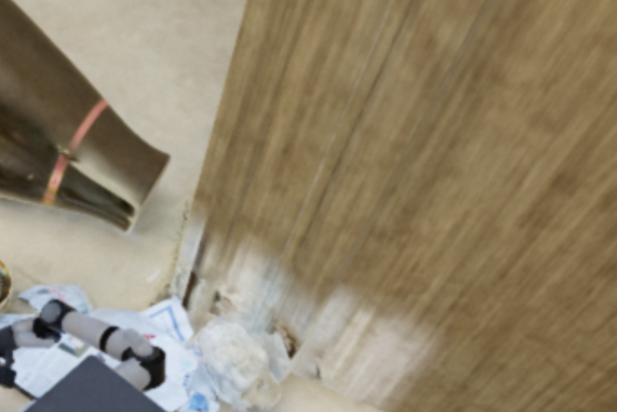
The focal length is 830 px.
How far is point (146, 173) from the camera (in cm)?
231.4
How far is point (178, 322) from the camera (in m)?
2.31
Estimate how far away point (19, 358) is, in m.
2.12
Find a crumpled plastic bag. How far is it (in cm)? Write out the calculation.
Pixel: (238, 369)
Opposite edges: (205, 325), (267, 409)
Span in pixels = sqrt((267 - 205)^2 + (409 - 325)^2) = 104 px
Actual span ≈ 28.7 cm
Depth = focal length * actual span / span in pixels = 830 * 28.7 / 104 = 229.0 cm
